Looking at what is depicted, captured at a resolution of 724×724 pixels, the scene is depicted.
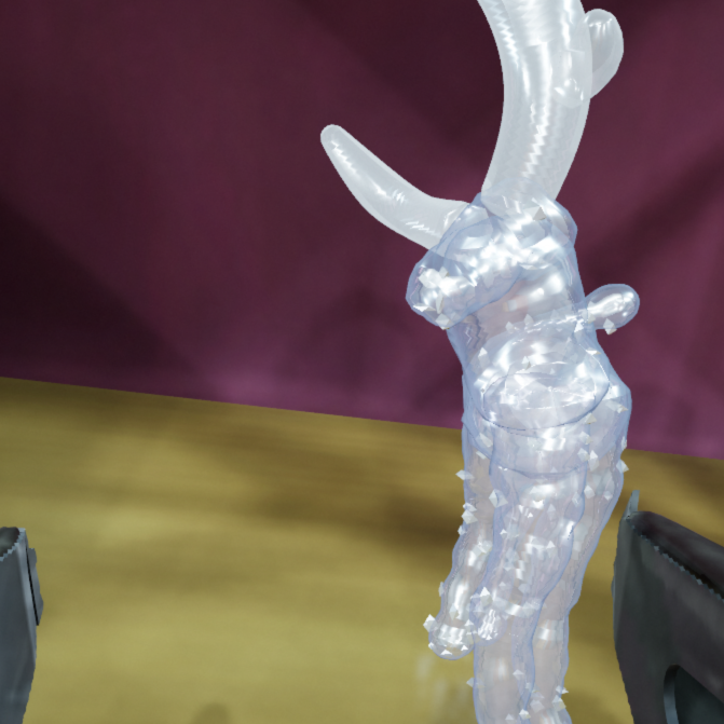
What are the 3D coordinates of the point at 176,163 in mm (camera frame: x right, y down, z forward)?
(-67, -72, 340)

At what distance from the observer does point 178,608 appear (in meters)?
0.208

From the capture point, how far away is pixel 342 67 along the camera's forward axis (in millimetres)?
329

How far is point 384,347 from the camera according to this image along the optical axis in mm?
367

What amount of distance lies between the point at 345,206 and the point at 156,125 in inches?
2.88

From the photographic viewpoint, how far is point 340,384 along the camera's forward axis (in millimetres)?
368

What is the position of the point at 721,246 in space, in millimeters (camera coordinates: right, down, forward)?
(136, -44, 359)

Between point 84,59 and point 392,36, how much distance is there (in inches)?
4.26

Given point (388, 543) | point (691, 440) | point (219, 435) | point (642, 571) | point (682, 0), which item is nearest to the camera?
point (642, 571)

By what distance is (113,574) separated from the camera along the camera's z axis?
0.218m

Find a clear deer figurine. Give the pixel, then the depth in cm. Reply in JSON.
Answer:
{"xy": [531, 480], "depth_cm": 14.8}

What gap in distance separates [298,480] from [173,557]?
0.195ft

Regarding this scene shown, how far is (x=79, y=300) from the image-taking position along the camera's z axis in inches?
14.10

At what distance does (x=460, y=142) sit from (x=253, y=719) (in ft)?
0.745

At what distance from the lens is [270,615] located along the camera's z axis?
21.1 cm

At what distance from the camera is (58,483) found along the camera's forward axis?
10.13 inches

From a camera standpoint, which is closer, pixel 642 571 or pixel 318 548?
pixel 642 571
